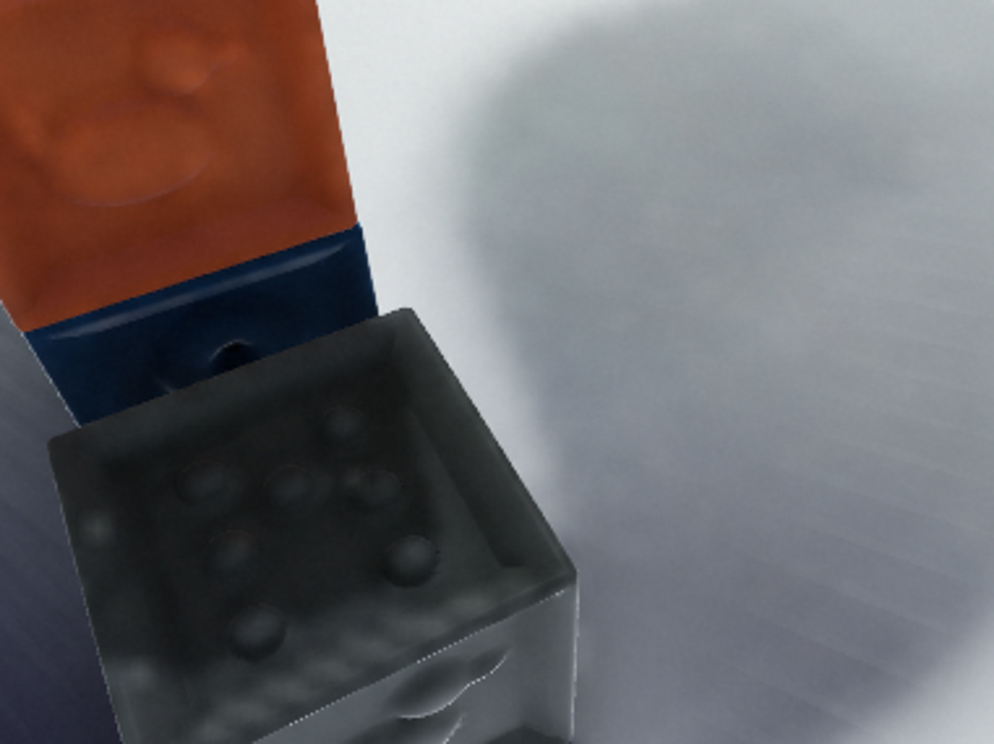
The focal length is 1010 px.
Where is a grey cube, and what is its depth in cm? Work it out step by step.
Location: (376, 614)
Endpoints: (107, 681), (544, 518)
Span in the image = sqrt((544 - 107)^2 + (681 - 518)^2) = 466 px
Real span ≈ 5.4 cm
Depth = focal length * real span / span in the image = 1010 * 5.4 / 466 = 11.7 cm
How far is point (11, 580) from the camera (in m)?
0.185
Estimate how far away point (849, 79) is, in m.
0.287
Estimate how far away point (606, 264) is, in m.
0.238
